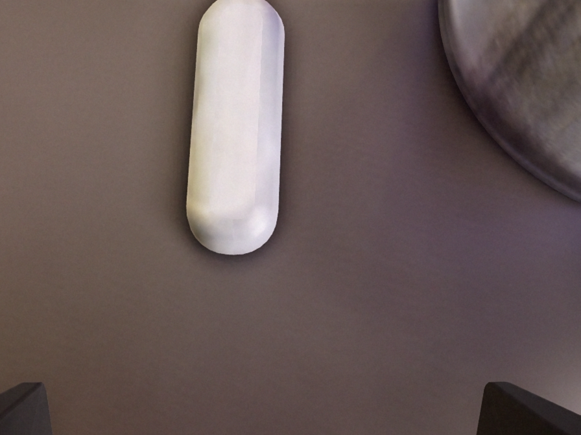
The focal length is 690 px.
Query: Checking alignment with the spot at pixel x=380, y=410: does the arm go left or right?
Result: right
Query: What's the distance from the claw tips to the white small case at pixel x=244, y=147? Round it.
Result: roughly 4 inches
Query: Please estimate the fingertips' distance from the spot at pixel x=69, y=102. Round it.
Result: roughly 5 inches
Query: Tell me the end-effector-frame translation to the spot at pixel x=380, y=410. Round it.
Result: 1 inch to the right, 2 inches down and 3 inches forward
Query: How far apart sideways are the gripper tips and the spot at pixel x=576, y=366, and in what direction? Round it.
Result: 3 inches to the right
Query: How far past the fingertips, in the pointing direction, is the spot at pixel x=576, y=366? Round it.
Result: roughly 3 inches
